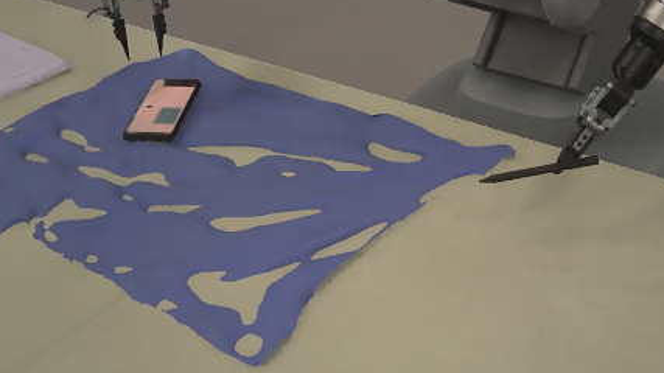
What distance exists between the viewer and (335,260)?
1278 mm

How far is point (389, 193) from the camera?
137.9 centimetres

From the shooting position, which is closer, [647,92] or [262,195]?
[262,195]

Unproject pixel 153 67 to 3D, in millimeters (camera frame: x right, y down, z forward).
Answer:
(-284, -189, 1730)

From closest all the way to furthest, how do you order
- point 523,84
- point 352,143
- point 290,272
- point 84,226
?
point 290,272 < point 84,226 < point 352,143 < point 523,84

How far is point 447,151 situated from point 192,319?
1.412 ft

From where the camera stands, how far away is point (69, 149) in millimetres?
1533

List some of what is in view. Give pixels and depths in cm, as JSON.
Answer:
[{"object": "smartphone", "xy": [181, 94], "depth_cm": 161.7}]

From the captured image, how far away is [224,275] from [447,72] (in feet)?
3.103

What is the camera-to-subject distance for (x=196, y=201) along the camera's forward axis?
1411mm

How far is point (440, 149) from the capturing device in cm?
144.9

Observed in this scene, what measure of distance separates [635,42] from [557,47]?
2.044 ft

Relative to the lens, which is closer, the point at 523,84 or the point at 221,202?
the point at 221,202

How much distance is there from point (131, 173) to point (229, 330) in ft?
1.208

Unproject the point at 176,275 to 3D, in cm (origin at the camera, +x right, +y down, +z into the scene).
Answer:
(-18.3, 10.5, 128.7)

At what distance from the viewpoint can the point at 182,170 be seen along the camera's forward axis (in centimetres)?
147.2

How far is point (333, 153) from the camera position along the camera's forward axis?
147.0cm

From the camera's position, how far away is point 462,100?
74.07 inches
